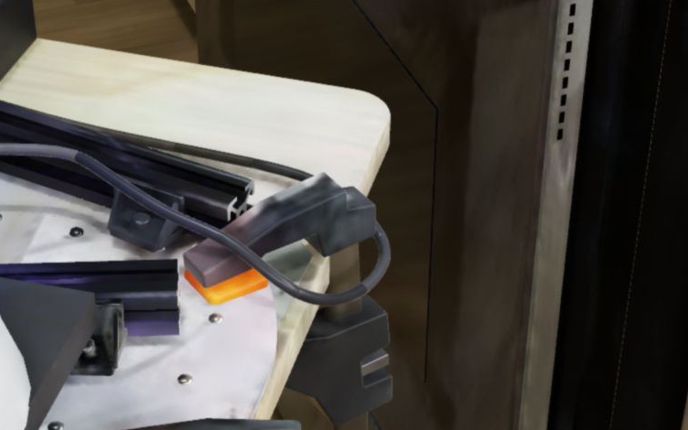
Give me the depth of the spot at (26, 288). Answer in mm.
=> 675 millimeters.
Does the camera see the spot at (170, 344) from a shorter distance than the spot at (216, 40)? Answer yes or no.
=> Yes.
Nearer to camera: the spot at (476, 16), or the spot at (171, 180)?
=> The spot at (171, 180).
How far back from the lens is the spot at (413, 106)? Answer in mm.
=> 1155 millimeters.
